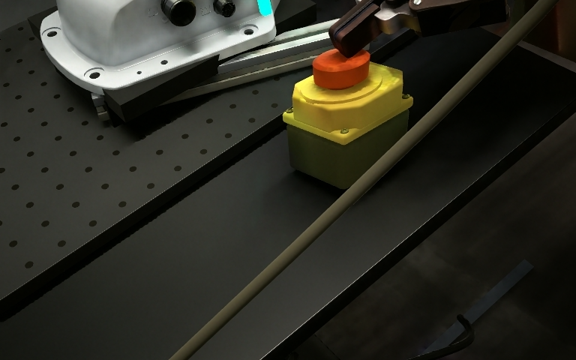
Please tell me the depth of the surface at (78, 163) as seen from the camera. About 50.0 cm
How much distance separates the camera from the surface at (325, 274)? About 43.7 cm
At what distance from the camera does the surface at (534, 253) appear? About 144.0 cm
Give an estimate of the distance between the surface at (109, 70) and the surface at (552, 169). About 138.0 cm
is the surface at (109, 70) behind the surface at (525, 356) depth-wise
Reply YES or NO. NO
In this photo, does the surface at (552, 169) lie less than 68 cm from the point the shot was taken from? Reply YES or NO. NO
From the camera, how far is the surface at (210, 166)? About 49.5 cm
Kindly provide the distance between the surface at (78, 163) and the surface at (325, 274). About 21.8 cm
